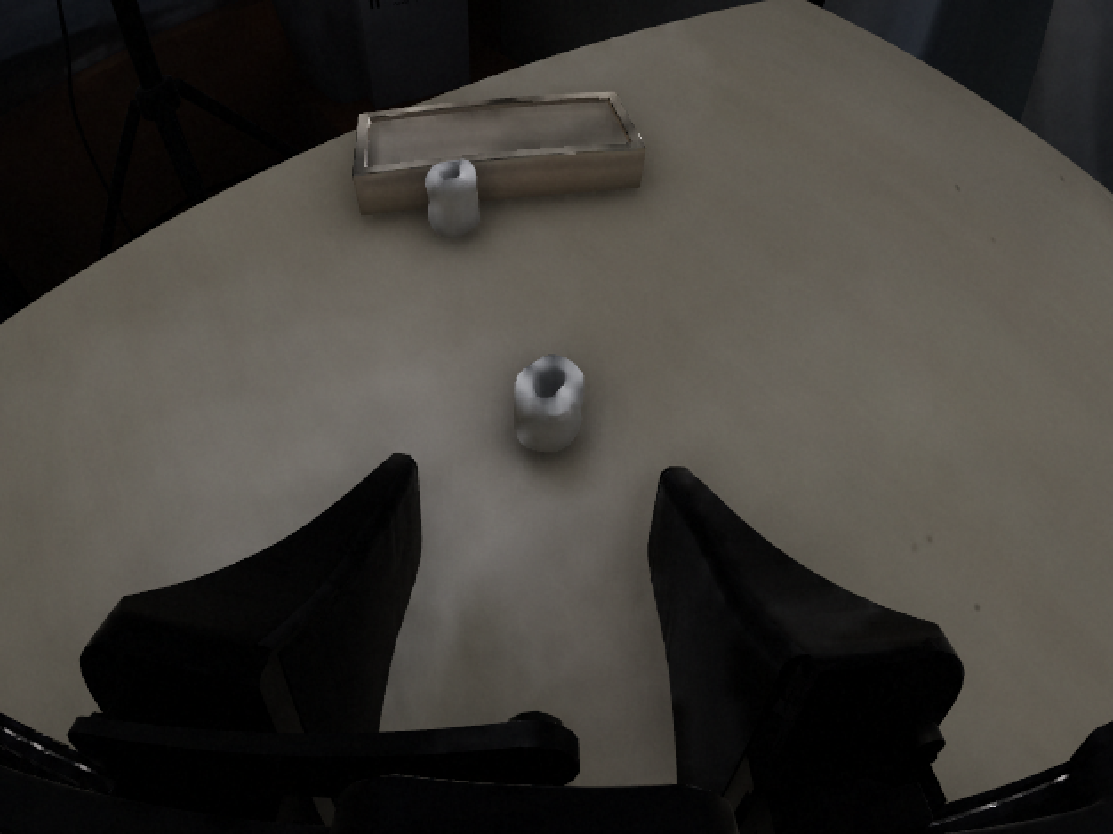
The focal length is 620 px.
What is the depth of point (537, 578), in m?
0.148
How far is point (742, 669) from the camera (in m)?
0.061
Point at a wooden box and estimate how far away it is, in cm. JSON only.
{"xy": [564, 125], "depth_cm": 23.9}
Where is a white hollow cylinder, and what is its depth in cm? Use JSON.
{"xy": [541, 400], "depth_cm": 15.2}
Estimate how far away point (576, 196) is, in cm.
23.9
